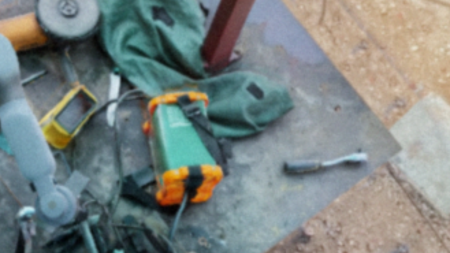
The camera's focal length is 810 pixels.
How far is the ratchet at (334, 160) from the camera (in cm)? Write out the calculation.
True size ≈ 25.0 cm
Edges: (284, 170), (366, 154)
Apparent size = sqrt((366 - 284)^2 + (170 - 154)^2) = 84 px
Depth = focal length * true size / apparent size = 810 * 25.0 / 84 = 241.1 cm
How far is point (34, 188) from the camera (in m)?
1.82
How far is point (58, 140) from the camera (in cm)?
220.8
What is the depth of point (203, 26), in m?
2.28
